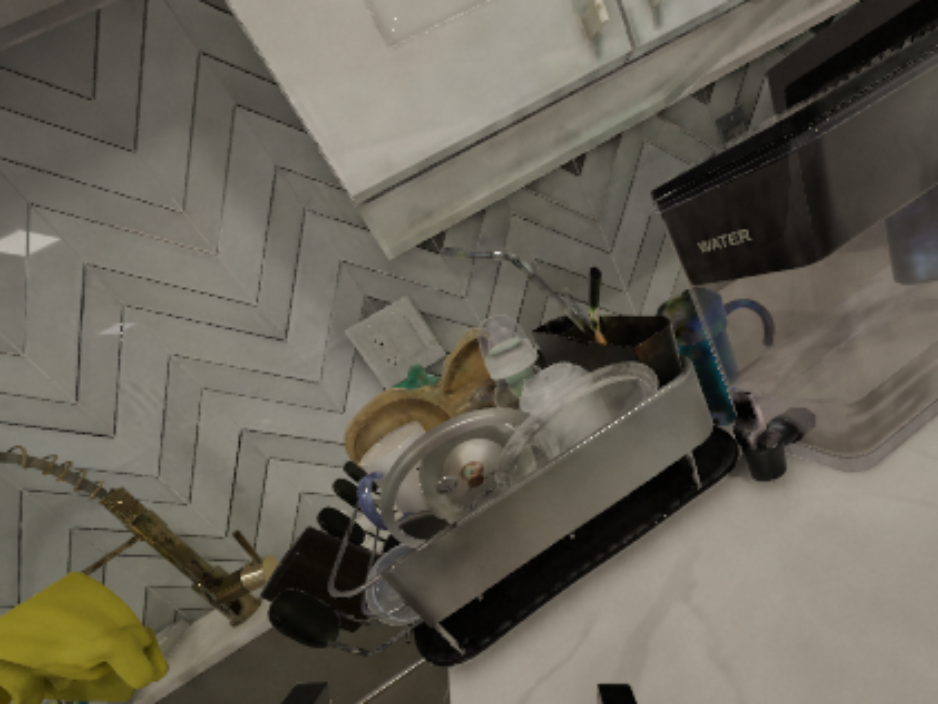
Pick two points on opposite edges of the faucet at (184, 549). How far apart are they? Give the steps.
Actual span ≈ 27.0 cm
Edges: (119, 488), (253, 613)
Span in pixels = √((253 - 119)² + (613 - 488)²) = 183 px
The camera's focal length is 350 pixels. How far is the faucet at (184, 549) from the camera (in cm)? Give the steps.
Distance from the camera = focal length · actual span / span in pixels = 350 · 27.0 / 183 = 51.6 cm
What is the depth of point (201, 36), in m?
0.473
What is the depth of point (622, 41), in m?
0.317
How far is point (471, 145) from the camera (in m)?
0.327
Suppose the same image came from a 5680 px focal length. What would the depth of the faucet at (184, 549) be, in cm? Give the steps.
Distance from the camera = focal length · actual span / span in pixels = 5680 · 27.0 / 183 = 838.0 cm
